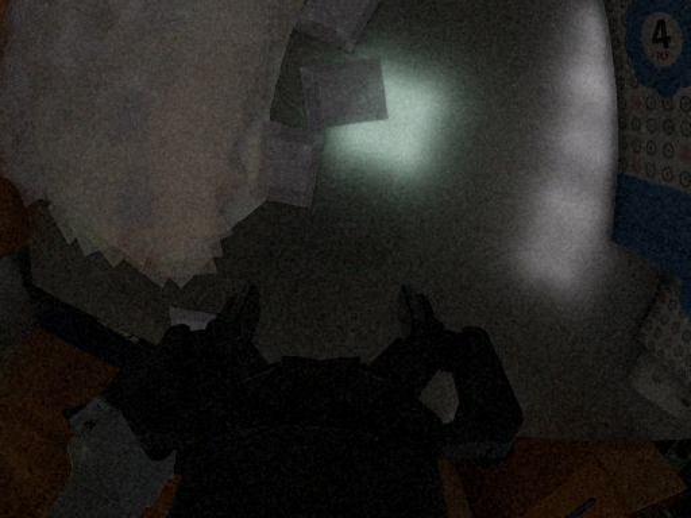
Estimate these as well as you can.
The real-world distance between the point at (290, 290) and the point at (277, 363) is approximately 20.1 cm.
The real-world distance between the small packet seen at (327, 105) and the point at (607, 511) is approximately 68.6 cm.
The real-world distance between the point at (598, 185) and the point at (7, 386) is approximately 173.0 cm.
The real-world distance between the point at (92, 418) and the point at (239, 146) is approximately 48.1 cm.
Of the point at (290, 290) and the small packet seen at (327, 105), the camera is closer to the small packet seen at (327, 105).
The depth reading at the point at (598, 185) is 28.2 cm.
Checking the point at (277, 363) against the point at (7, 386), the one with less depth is the point at (277, 363).
